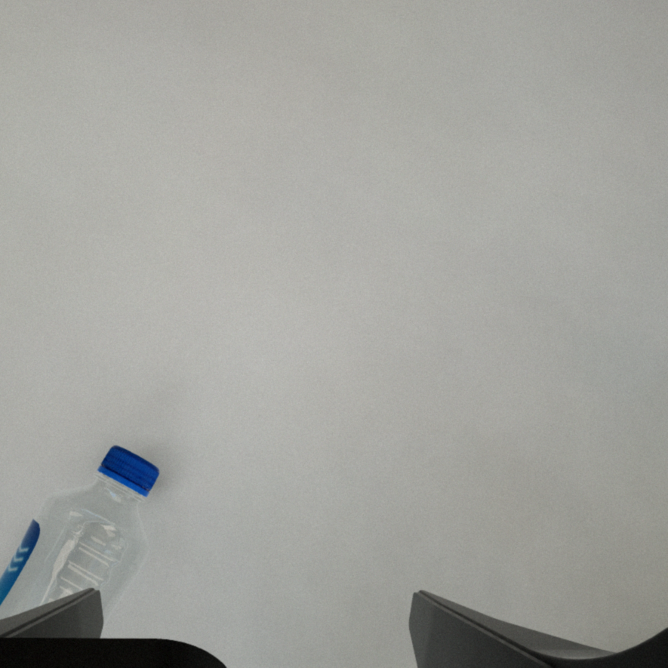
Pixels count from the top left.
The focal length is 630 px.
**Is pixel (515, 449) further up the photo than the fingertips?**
yes

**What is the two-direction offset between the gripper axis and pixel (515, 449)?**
15.6 centimeters right, 12.5 centimeters down

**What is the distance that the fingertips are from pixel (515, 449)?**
~29.2 centimeters

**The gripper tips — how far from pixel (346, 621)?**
~23.9 centimeters

